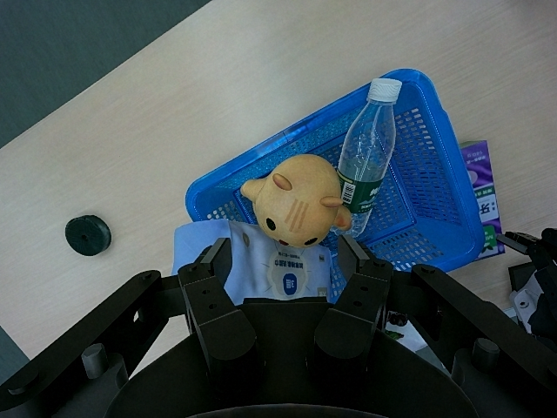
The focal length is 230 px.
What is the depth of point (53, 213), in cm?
47.4
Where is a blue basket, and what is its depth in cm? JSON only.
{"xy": [419, 96], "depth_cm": 27.2}
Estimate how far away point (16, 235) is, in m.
0.496
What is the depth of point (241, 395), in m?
0.052
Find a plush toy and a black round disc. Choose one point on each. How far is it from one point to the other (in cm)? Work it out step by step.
Plush toy: at (305, 214), depth ≈ 21.5 cm
Black round disc: at (91, 239), depth ≈ 45.9 cm
Difference in the image plane ≈ 40.3 cm
Depth difference = 45.9 - 21.5 = 24.4 cm
Total distance = sqrt(difference in the image plane^2 + depth difference^2) = sqrt(40.3^2 + 24.4^2) = 47.1 cm
